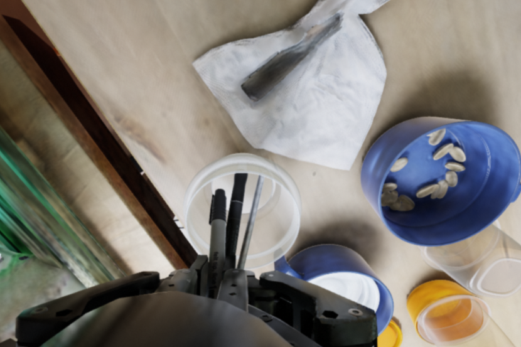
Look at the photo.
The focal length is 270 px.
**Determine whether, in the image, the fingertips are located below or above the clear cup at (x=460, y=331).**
above

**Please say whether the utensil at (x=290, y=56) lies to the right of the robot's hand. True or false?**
true

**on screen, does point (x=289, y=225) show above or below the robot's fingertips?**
above

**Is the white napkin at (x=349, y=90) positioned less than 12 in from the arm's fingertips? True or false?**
true

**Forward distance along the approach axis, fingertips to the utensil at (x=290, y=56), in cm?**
1.6

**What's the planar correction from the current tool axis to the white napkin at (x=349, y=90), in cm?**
right by 10.9 / up by 13.9

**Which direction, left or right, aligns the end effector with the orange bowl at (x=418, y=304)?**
right

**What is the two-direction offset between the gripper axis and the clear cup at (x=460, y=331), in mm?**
right by 225 / down by 80

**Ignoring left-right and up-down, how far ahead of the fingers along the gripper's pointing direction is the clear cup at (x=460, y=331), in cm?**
6.7

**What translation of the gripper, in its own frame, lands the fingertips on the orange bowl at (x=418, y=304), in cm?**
right by 21.0 / down by 7.2 / forward by 10.3

